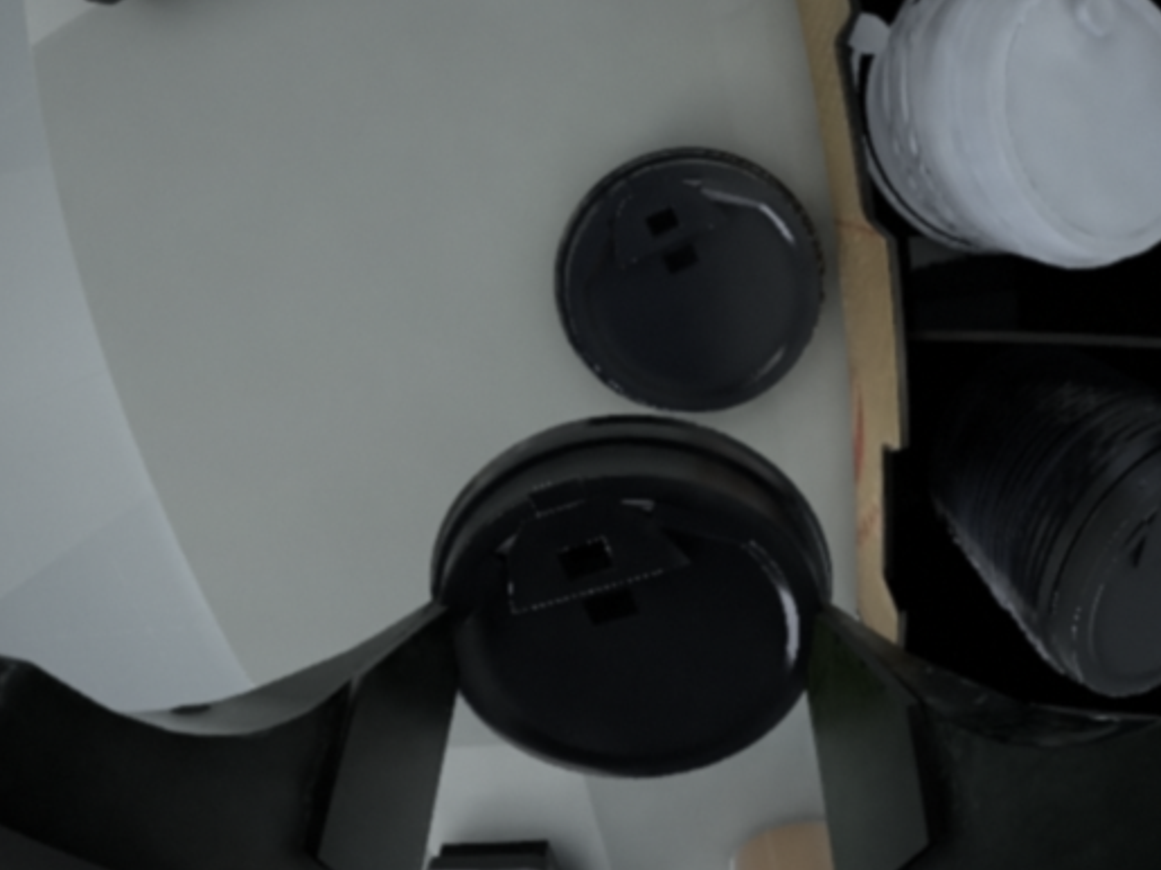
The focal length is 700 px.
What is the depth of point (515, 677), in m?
0.147
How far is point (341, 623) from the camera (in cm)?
29.0
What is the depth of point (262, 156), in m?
0.212
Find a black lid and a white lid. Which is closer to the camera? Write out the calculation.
Black lid: at (661, 298), depth ~ 21.4 cm
White lid: at (869, 34), depth ~ 17.6 cm
Comparison: 17.6 < 21.4
Closer: white lid
